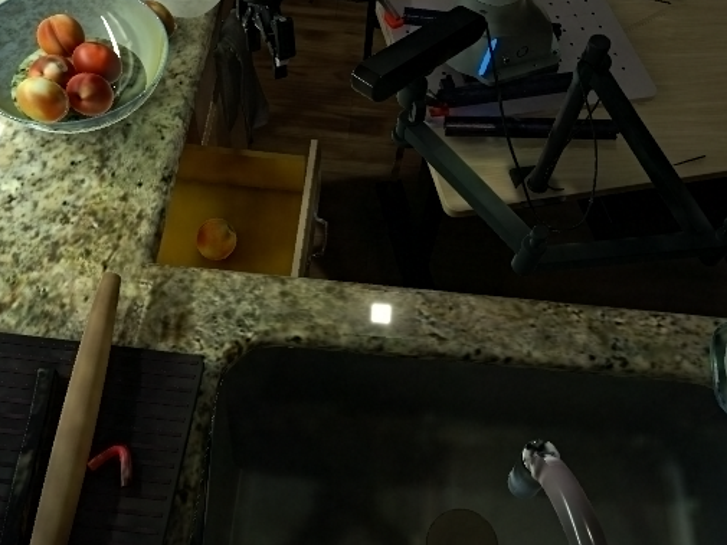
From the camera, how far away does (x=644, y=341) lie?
102.1 centimetres

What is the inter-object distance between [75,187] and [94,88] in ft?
0.497

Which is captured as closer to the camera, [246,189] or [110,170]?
[110,170]

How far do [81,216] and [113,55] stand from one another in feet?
0.873

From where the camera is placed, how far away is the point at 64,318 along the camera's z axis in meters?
0.977

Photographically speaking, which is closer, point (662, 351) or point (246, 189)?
point (662, 351)

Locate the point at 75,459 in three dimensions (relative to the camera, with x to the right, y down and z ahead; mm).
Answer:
(-327, 213, 837)

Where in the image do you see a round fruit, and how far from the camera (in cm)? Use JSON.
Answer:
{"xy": [220, 235], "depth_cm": 118.3}

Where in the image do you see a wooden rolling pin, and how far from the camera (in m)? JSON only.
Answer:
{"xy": [55, 505], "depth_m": 0.808}

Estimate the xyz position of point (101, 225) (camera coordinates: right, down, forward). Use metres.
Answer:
(-0.376, -0.068, 1.054)

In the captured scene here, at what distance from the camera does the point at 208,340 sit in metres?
0.975

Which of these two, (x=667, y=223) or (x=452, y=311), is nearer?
(x=452, y=311)

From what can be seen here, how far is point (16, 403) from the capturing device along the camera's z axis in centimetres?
90.3

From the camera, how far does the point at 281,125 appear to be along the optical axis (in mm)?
2359

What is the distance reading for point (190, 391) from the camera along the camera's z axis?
92.5 centimetres

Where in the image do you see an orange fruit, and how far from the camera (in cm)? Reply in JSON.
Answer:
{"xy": [64, 32], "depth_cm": 111.9}

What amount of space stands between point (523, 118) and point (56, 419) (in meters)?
0.849

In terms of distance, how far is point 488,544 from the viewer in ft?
3.591

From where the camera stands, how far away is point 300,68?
249.4cm

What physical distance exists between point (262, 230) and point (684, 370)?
2.329 feet
